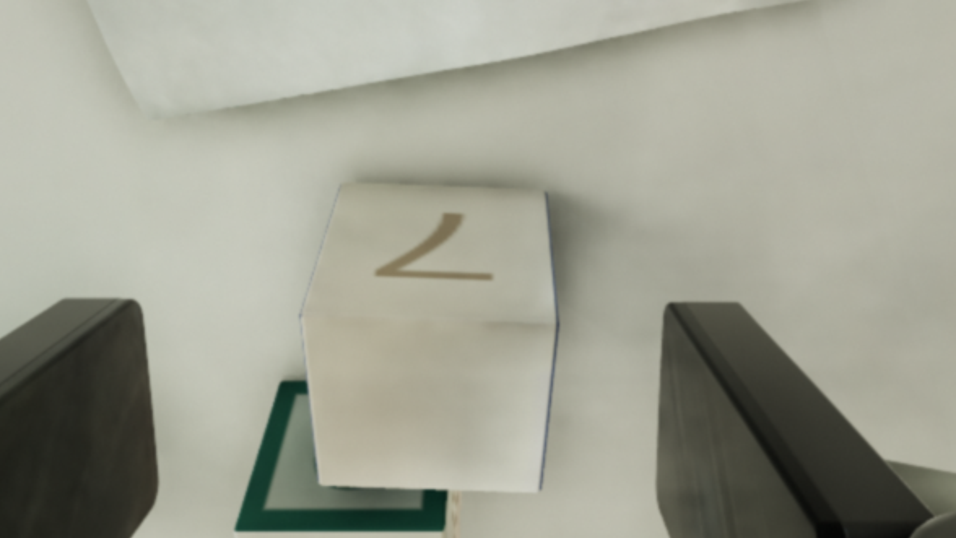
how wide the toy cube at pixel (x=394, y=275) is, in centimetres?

3.0

